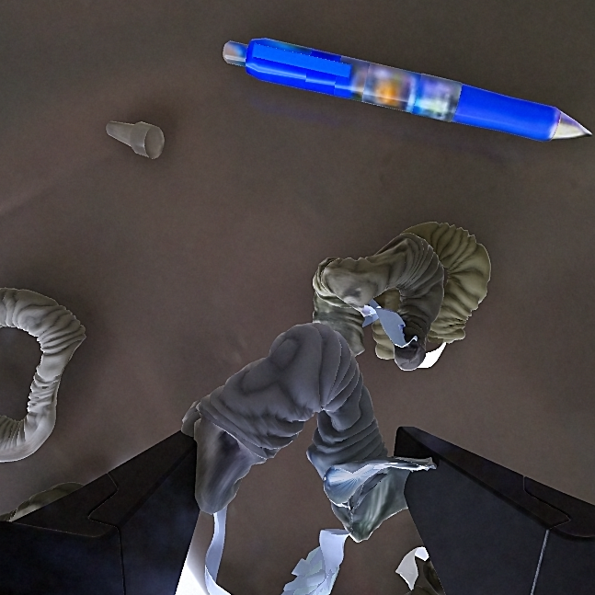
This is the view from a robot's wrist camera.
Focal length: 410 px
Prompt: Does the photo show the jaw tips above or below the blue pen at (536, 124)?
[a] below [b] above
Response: [a]

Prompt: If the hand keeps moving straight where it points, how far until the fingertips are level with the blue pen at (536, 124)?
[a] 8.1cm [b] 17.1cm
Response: [a]

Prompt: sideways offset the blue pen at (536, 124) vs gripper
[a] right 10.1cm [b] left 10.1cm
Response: [a]

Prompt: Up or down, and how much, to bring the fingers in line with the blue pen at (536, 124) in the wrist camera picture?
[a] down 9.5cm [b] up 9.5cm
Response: [b]

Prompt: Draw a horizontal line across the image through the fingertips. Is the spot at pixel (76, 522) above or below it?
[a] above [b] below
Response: [b]

